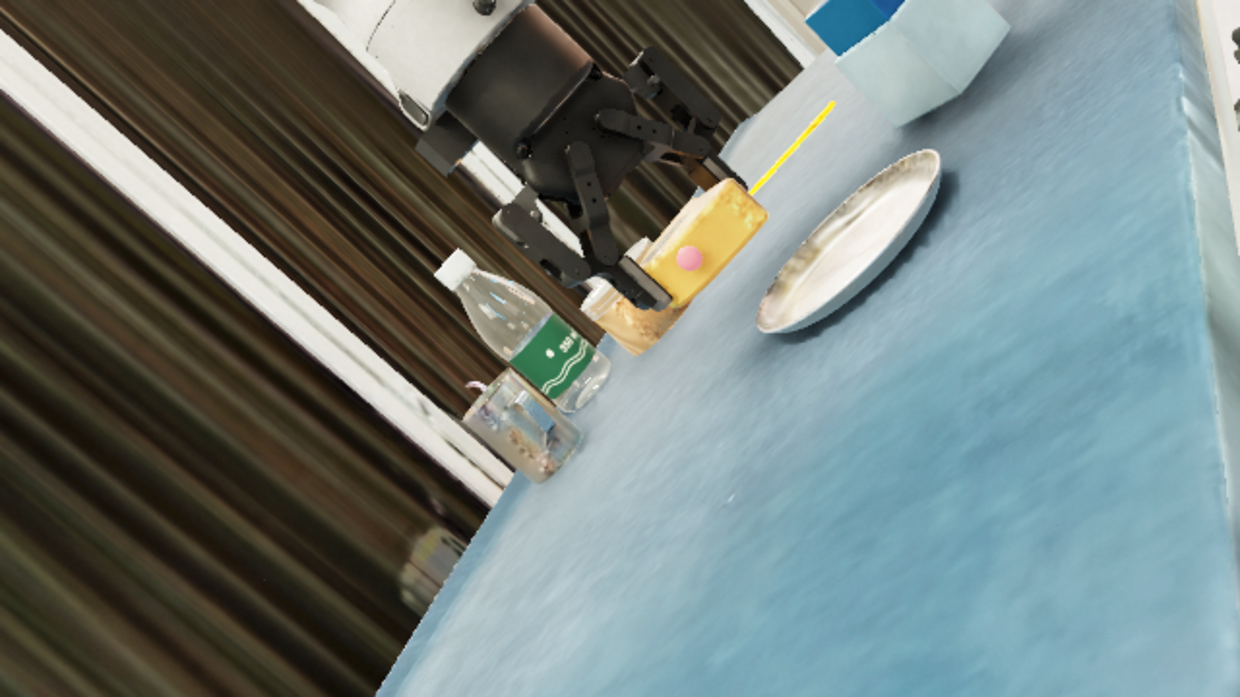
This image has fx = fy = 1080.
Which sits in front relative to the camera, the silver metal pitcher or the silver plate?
the silver plate
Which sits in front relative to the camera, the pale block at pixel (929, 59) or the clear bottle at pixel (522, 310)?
the pale block
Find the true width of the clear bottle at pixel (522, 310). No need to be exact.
approximately 0.06m
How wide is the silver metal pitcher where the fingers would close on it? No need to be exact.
approximately 0.05m
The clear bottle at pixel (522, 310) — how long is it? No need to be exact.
approximately 0.15m
